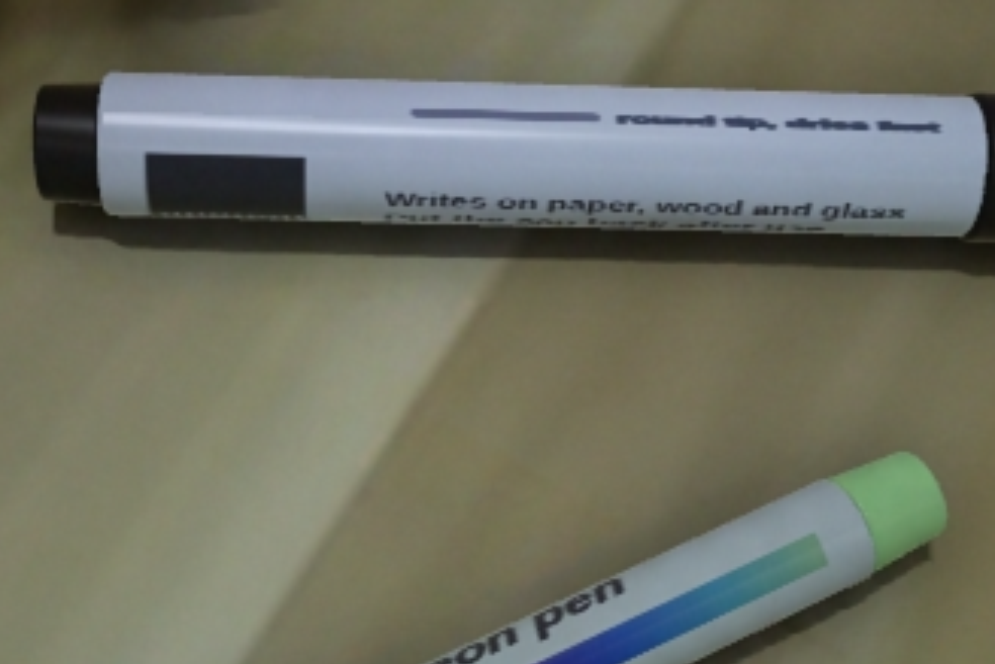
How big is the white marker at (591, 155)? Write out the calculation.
Actual size ≈ 10.6 cm
Endpoints: (33, 142), (985, 165)
Size in the image = √((985 − 33)² + (165 − 142)²) = 952 px
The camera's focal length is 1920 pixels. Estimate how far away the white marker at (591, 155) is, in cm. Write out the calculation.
Distance from the camera = focal length × actual size / size in the image = 1920 × 10.6 / 952 = 21.4 cm
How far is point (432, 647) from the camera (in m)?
0.209
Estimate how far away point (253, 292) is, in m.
0.223
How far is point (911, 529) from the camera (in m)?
0.206
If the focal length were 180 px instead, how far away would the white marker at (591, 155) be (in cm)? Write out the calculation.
Distance from the camera = focal length × actual size / size in the image = 180 × 10.6 / 952 = 2.0 cm
